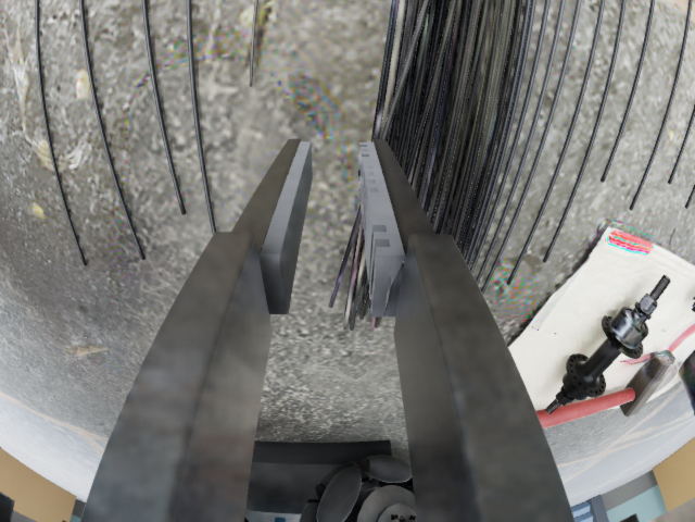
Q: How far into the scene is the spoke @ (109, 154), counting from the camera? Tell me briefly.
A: The camera sees the spoke @ (109, 154) at a depth of 124mm.
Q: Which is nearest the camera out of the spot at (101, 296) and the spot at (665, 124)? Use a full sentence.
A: In this photo, of the spot at (101, 296) and the spot at (665, 124), the one closer to the camera is the spot at (665, 124).
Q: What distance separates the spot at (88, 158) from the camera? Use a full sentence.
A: From where the picture was taken, the spot at (88, 158) is about 125mm away.
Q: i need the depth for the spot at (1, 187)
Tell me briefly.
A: From the lens, the spot at (1, 187) is about 127mm away.
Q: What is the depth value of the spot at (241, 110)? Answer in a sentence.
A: The distance between the camera and the spot at (241, 110) comes out to 120mm.
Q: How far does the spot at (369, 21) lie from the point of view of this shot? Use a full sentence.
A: Seen from the camera, the spot at (369, 21) lies at a depth of 101mm.
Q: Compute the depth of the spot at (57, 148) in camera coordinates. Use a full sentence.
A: From where the picture was taken, the spot at (57, 148) is about 120mm away.
